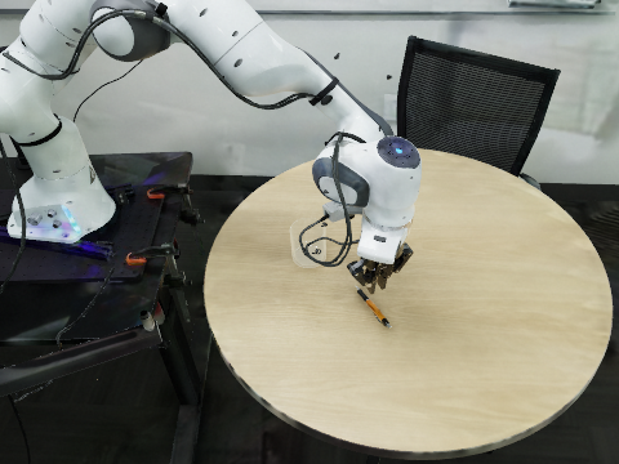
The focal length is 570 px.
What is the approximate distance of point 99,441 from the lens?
6.002 feet

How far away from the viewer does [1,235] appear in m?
1.283

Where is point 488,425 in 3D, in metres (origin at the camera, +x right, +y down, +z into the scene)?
(0.324, 0.352, 1.022)

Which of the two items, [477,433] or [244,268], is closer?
[477,433]

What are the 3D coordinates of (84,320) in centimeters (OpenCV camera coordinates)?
(-44.3, 17.4, 115.2)

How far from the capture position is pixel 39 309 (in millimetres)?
1177

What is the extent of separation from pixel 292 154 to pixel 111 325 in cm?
152.0

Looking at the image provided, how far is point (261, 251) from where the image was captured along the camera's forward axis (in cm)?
137.3

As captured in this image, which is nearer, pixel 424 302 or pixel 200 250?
pixel 424 302

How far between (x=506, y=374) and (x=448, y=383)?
0.117 m

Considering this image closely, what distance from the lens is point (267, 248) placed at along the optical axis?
4.532 ft

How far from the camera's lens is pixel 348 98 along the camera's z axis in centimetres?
97.1

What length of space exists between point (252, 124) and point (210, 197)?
435 mm

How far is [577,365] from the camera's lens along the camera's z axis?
3.615 feet

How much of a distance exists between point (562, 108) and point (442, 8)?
66.8 centimetres

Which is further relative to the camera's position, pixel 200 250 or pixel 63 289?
pixel 200 250

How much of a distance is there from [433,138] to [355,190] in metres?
0.994

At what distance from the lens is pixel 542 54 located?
210.4 centimetres

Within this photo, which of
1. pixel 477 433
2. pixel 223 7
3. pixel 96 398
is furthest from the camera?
pixel 96 398

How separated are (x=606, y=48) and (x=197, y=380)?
186.4 cm

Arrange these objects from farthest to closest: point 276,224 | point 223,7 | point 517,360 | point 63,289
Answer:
1. point 276,224
2. point 63,289
3. point 517,360
4. point 223,7

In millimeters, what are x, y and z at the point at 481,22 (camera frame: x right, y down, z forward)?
(624, -759, 2045)

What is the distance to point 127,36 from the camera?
2.725 ft
